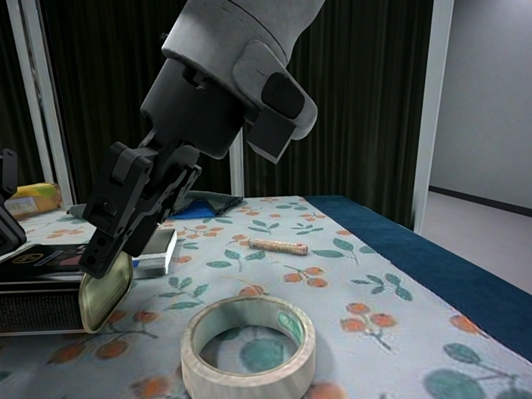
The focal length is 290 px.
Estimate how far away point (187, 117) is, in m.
0.202
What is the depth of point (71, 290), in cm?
21.8
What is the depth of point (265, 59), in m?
0.198
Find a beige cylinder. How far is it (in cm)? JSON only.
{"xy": [273, 247], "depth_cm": 40.0}
